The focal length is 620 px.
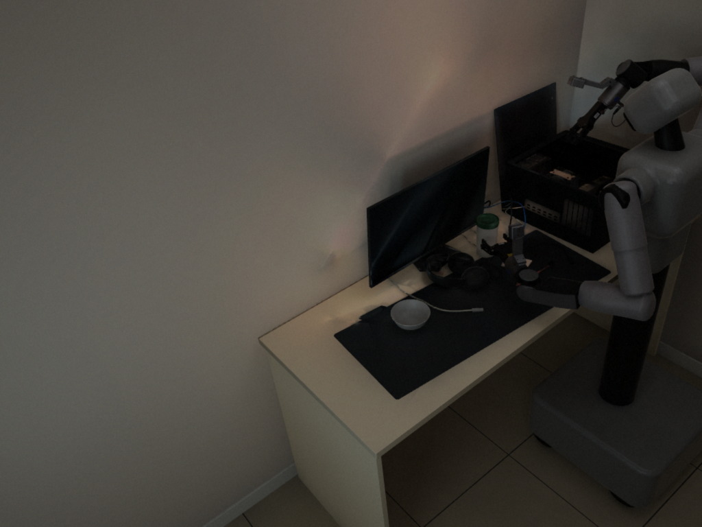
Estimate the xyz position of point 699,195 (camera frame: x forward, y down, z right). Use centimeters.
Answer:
(171.5, -18.9, 96.5)

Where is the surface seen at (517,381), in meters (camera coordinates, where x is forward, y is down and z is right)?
(2.732, 0.522, 0.733)

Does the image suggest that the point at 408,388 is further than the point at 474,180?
No

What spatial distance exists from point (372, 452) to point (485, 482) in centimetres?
92.6

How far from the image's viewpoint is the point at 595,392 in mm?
2327

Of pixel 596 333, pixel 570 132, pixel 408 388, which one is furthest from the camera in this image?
pixel 596 333

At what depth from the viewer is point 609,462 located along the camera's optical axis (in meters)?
2.15

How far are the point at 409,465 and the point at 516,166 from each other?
1.23 metres

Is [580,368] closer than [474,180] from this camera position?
No

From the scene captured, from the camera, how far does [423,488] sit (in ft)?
7.75

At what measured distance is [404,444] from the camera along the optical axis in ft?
8.30

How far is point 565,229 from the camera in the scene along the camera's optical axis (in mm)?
2230

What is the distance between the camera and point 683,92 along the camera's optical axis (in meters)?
1.59

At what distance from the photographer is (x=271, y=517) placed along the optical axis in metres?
2.33

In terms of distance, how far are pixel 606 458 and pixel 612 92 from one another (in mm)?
1236

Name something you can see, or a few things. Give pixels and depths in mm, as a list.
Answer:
- black monitor [408, 211]: 2010 mm
- black headphones [466, 264]: 2126 mm
- white bowl [418, 317]: 1989 mm

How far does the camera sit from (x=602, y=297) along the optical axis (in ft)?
5.66

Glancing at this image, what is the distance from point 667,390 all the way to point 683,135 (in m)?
1.02
